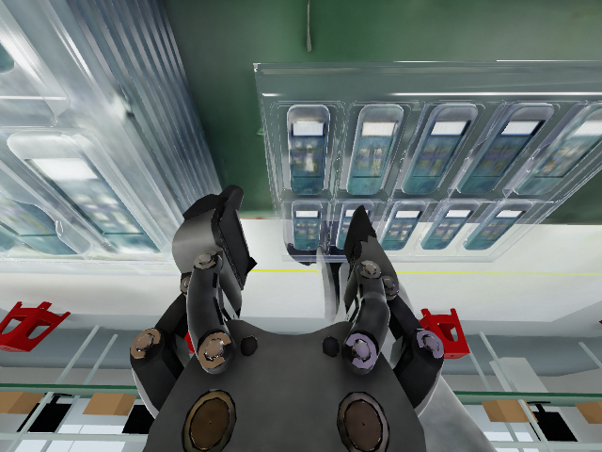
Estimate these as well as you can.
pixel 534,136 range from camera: 25 cm
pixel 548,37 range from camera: 20 cm
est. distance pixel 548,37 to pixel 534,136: 11 cm
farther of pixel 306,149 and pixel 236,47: pixel 306,149
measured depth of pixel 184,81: 23 cm
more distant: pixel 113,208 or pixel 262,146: pixel 262,146
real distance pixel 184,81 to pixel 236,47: 7 cm
